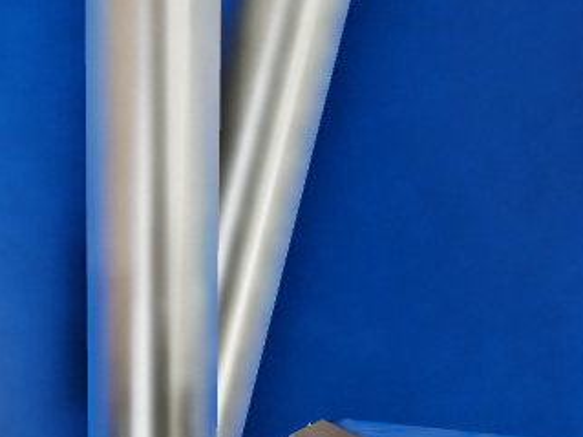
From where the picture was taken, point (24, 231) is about 11.7cm away.
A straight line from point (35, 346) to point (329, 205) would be 2.4cm long.
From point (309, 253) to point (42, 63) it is 2.4cm.
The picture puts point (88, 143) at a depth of 10.2cm.
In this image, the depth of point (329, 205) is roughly 11.8cm.
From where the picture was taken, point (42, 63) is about 11.5cm away.
